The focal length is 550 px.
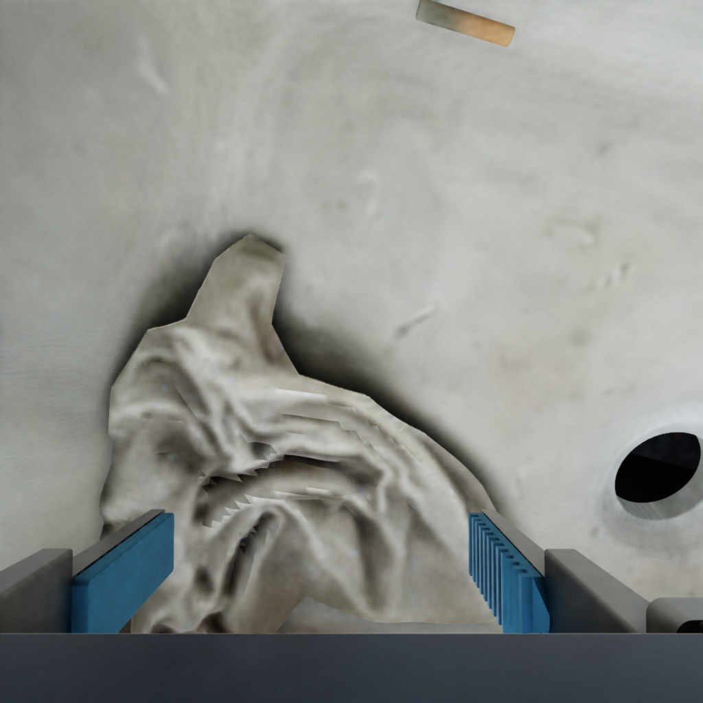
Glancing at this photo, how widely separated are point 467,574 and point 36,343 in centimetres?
15.5

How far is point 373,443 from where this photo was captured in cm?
17.4

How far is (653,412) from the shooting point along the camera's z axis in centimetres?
18.9

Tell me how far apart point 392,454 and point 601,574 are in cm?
9.3

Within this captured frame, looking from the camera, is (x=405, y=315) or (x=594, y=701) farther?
(x=405, y=315)

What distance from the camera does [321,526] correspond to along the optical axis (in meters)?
0.17

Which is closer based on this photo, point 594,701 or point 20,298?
point 594,701

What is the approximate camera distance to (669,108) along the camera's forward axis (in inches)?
5.83

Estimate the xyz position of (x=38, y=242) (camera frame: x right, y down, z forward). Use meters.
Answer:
(-0.066, -0.023, 0.115)

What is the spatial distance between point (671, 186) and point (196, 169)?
134 millimetres

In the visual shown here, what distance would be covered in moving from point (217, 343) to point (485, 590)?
9.1cm

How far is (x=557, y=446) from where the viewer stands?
192 mm

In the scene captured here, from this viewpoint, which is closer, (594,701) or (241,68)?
(594,701)

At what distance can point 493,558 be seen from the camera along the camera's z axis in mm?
121

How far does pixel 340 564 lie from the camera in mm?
182

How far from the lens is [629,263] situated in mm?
167

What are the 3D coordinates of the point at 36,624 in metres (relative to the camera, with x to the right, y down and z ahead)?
(-0.051, 0.044, 0.089)
